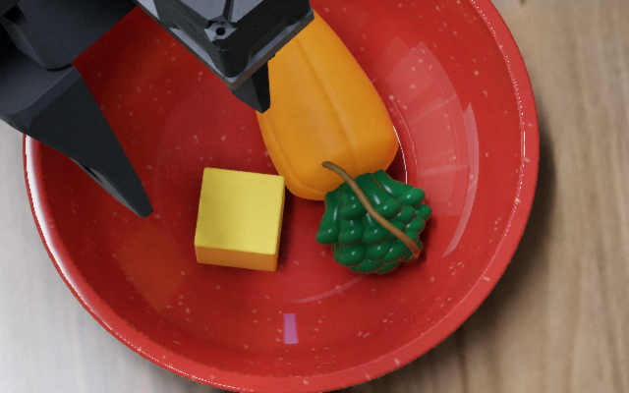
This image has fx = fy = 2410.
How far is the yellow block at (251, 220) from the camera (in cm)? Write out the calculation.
Actual size ≈ 2.8 cm
Edges: (197, 214), (281, 224)
Size in pixels = √((281 − 197)² + (224 − 214)²) = 85 px
Distance = focal length × actual size / size in pixels = 2410 × 2.8 / 85 = 79.4 cm
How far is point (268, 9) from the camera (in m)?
0.51
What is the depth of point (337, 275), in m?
0.81
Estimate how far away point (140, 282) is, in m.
0.79
